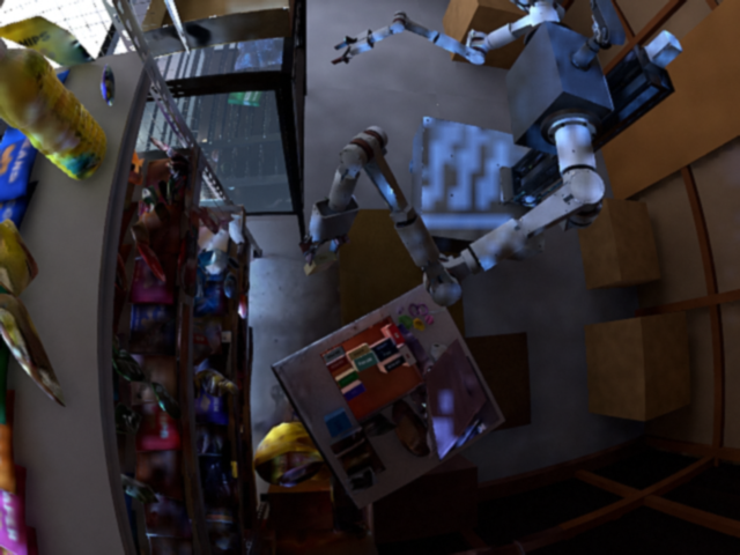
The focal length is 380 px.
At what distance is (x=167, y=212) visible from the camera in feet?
2.305

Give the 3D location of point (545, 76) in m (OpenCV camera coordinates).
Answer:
(0.453, -0.518, 0.825)

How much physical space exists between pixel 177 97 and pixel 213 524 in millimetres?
1112

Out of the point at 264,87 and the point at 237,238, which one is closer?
the point at 264,87

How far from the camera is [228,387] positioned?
2.990 ft

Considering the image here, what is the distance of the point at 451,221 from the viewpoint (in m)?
1.490

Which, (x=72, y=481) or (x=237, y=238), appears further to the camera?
(x=237, y=238)

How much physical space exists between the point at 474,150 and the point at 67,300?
1.572m

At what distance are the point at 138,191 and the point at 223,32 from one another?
0.396 meters

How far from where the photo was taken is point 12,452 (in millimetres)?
304

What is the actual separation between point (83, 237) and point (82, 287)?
6.5 cm

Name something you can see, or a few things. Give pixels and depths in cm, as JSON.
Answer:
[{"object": "yellow oil bottle", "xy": [21, 83], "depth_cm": 22.3}, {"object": "tea box", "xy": [323, 259], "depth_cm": 86.1}]

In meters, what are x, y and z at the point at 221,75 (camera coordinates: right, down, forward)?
(-0.304, -0.413, 0.670)

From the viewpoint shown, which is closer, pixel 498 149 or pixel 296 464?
pixel 296 464

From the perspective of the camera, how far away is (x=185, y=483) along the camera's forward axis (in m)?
0.655

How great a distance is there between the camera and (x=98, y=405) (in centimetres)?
36.5

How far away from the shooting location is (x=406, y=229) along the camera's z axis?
0.695m

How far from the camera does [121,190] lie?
0.449 m
